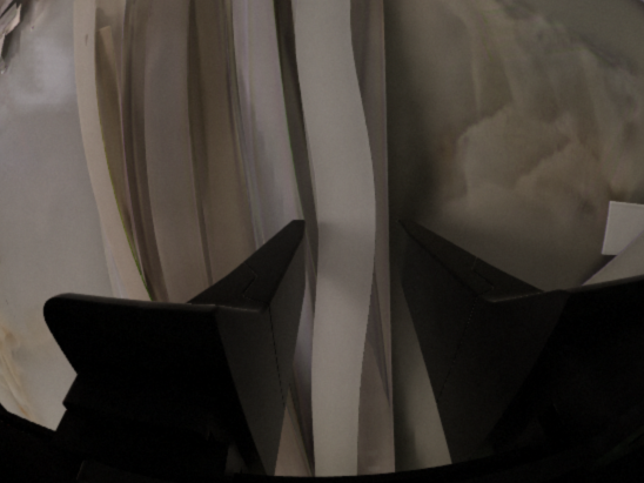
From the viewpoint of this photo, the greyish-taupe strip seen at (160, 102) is 11 cm away.
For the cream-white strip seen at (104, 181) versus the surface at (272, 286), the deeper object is the cream-white strip seen at (104, 181).
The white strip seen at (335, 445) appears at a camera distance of 12 cm.
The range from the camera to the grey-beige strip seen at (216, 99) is 11 cm.
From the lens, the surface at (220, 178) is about 11 cm away.
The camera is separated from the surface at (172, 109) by 11 cm.
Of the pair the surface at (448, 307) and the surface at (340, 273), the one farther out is the surface at (340, 273).
